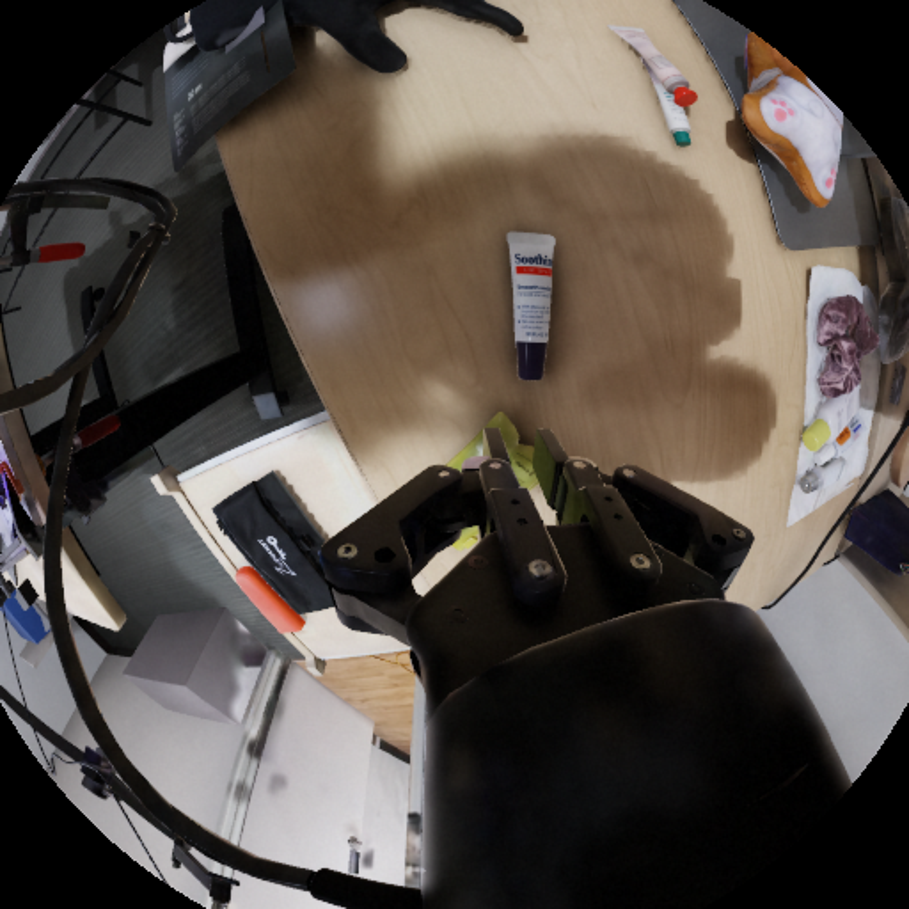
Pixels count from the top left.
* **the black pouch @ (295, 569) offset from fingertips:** Left 203 millimetres, then down 195 millimetres, then forward 105 millimetres
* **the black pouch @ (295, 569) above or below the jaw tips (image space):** Below
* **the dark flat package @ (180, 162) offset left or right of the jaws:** Left 227 millimetres
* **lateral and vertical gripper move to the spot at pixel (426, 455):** Left 47 millimetres, then down 30 millimetres
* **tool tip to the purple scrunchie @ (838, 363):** 306 millimetres
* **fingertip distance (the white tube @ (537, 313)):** 74 millimetres
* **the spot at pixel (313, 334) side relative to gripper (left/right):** Left
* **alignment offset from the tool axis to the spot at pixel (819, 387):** Right 309 millimetres, then up 39 millimetres
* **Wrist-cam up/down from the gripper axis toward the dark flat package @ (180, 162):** Up
